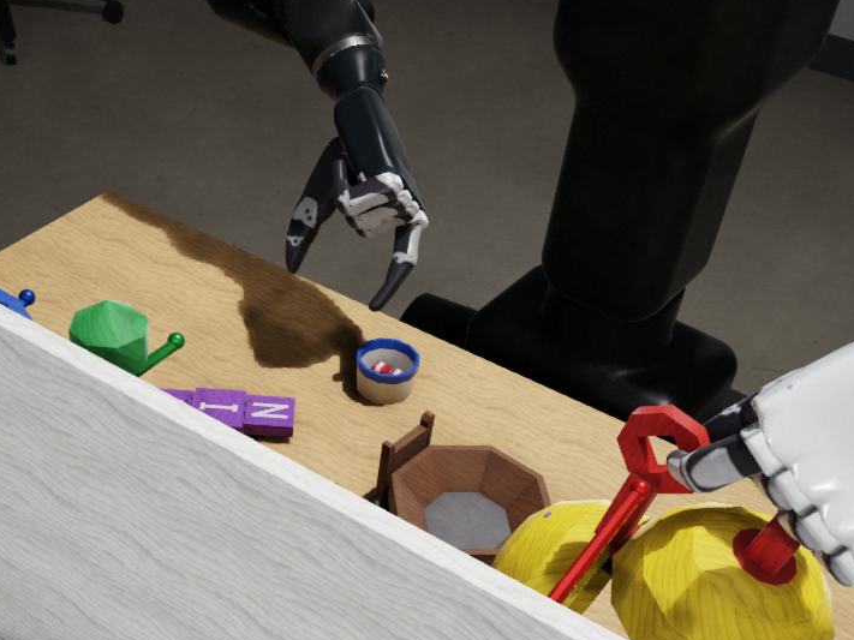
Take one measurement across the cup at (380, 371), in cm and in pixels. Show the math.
Actual size ≈ 4.7 cm
Edges: (356, 371), (417, 371)
Size in the image = 417 - 356 = 61 px
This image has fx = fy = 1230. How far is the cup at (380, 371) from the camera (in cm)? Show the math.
Distance = focal length * actual size / size in the image = 1230 * 4.7 / 61 = 94.8 cm
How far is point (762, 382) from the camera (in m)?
2.246
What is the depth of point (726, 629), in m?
0.540
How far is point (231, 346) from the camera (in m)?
0.993
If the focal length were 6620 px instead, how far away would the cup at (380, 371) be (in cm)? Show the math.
Distance = focal length * actual size / size in the image = 6620 * 4.7 / 61 = 510.1 cm
